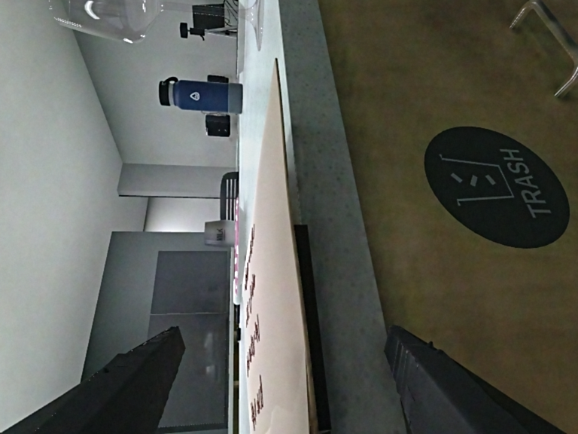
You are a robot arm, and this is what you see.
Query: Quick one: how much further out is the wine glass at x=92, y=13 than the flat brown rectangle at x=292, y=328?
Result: Around 0.247 m deeper.
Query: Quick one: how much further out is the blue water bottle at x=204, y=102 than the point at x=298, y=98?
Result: Around 0.842 m deeper.
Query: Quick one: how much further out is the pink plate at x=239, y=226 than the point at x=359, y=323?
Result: Around 0.587 m deeper.
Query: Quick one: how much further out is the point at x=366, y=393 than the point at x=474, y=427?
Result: Around 0.068 m deeper.
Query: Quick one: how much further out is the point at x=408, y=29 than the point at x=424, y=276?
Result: Around 0.132 m deeper.
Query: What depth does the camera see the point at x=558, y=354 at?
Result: 0.183 m.
